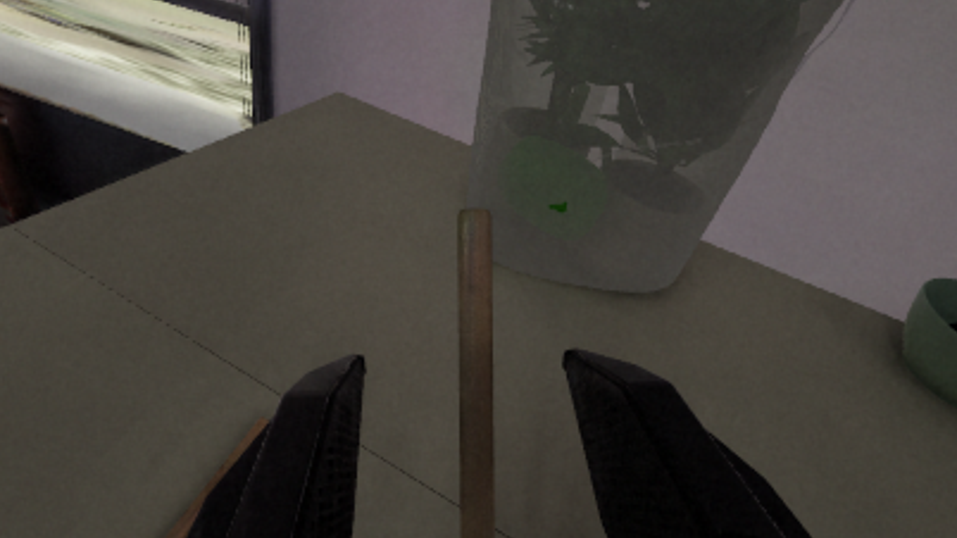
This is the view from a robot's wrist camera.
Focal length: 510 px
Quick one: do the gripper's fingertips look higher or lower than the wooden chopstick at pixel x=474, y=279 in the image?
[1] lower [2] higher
[1] lower
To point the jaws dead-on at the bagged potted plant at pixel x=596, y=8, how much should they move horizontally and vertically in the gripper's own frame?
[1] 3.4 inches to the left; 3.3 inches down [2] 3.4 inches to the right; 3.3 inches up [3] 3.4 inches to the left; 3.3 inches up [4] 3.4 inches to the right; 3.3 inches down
[2] 3.4 inches to the right; 3.3 inches up
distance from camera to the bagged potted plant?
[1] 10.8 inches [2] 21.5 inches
[1] 10.8 inches
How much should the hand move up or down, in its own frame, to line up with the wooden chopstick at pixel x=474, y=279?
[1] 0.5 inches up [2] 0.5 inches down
[1] 0.5 inches up
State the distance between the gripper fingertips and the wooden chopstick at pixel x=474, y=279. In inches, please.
0.7 inches
